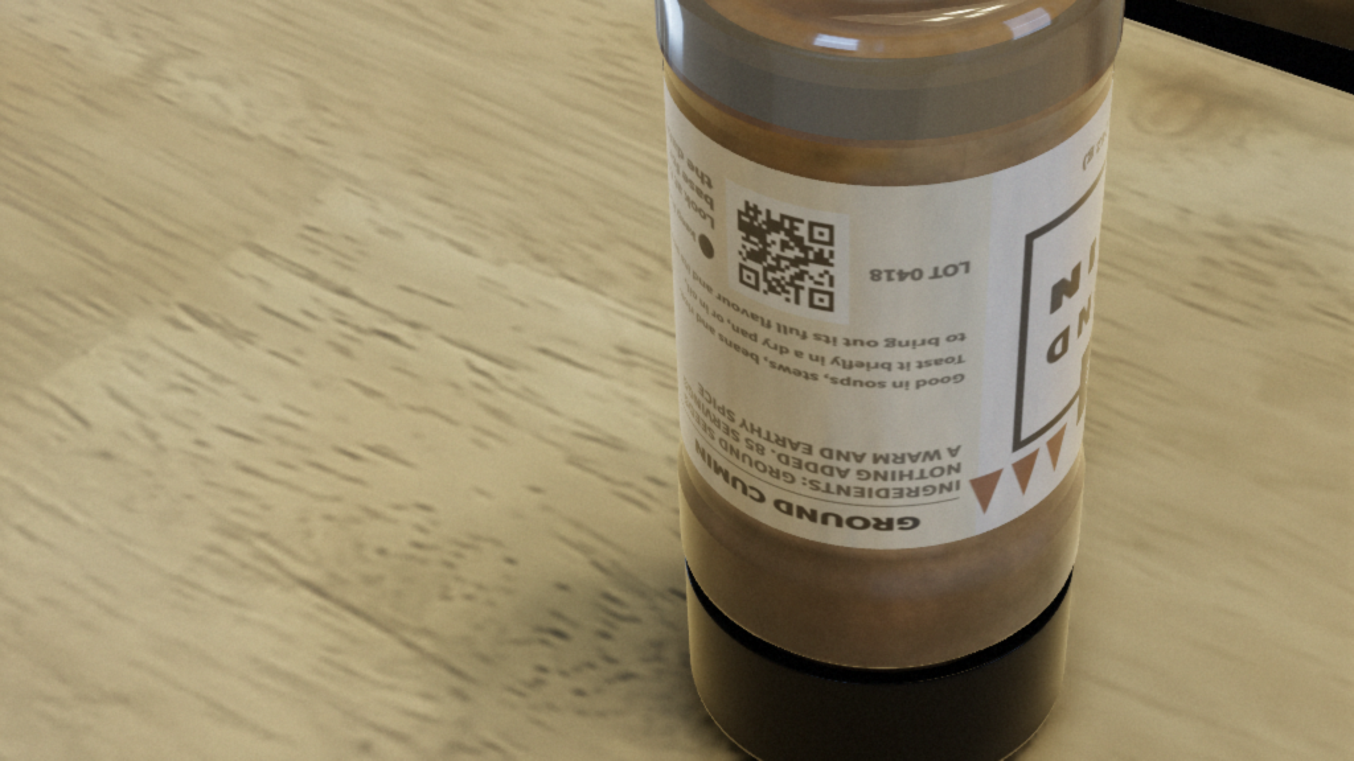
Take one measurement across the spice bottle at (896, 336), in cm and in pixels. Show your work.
True span ≈ 4.2 cm
Edge pixels: (676, 336), (1091, 336)
Apparent span = 1091 − 676 = 415 px
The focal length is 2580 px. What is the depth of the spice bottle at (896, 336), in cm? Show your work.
Distance from the camera = focal length × true span / apparent span = 2580 × 4.2 / 415 = 26.1 cm
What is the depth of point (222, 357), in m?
0.358
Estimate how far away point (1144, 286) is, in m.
0.361
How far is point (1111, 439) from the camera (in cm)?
33.6
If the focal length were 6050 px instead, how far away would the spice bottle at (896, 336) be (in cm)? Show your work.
Distance from the camera = focal length × true span / apparent span = 6050 × 4.2 / 415 = 61.2 cm
